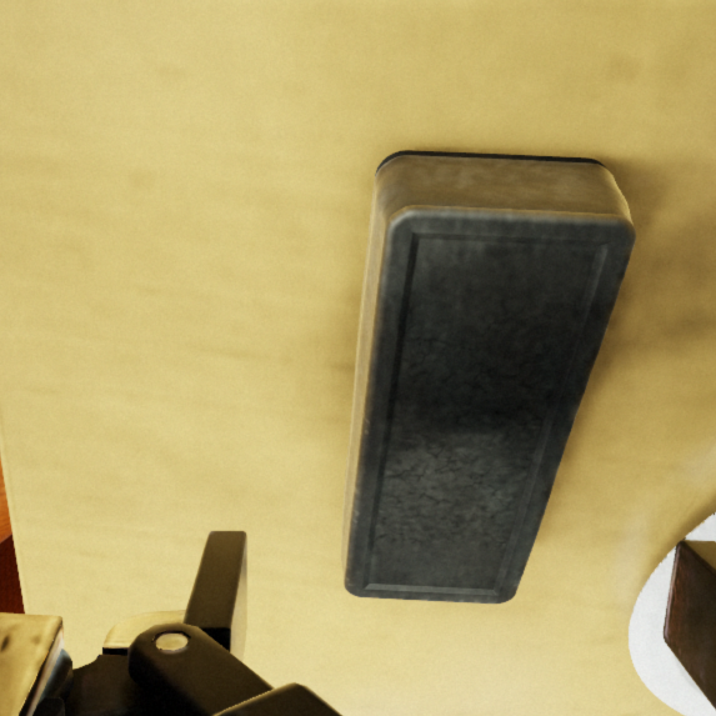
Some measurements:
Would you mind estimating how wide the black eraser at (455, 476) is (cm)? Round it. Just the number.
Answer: 5
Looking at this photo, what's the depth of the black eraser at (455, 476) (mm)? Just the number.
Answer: 209
